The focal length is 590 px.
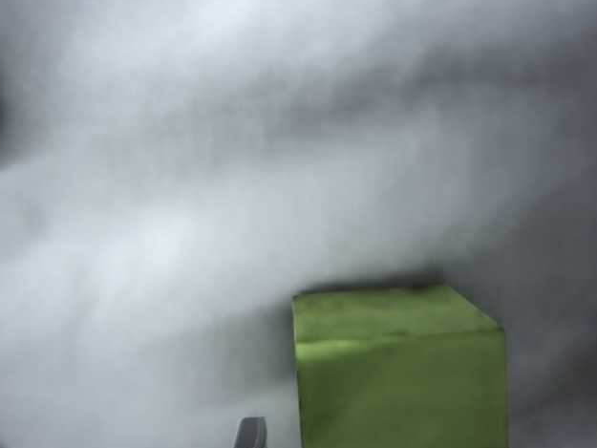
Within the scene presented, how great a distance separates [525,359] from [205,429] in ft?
0.377

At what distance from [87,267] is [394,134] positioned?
114mm

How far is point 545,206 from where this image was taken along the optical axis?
202 mm

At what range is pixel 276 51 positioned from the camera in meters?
0.193

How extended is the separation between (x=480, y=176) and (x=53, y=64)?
14.8cm

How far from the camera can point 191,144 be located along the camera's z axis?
0.643 feet

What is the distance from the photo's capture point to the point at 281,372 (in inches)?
8.11

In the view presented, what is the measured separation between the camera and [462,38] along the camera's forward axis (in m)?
0.194

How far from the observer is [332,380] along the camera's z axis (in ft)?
0.498

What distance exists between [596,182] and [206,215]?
0.133 meters

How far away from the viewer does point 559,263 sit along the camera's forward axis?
20.4 cm

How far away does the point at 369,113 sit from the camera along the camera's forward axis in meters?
0.196

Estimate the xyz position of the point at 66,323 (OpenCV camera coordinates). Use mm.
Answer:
(-80, 34, 202)

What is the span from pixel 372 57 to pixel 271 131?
0.135 ft

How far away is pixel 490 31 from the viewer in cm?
19.4

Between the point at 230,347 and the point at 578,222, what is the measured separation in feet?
0.417

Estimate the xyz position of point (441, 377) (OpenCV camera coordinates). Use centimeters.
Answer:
(3.7, 4.0, 15.3)

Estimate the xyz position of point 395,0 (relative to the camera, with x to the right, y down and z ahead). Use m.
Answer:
(0.032, -0.074, 0.192)
